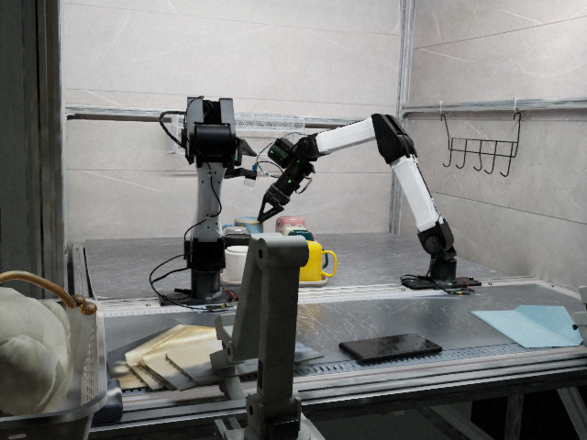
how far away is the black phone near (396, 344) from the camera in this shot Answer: About 1.08 m from the camera.
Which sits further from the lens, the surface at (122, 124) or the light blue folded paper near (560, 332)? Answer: That's the surface at (122, 124).
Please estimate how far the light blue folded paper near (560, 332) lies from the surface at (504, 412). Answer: Best guess: 1.08 m.
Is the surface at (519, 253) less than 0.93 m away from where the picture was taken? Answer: no
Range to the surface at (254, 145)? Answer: About 2.17 m.
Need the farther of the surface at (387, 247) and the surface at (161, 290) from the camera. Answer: My answer is the surface at (387, 247).
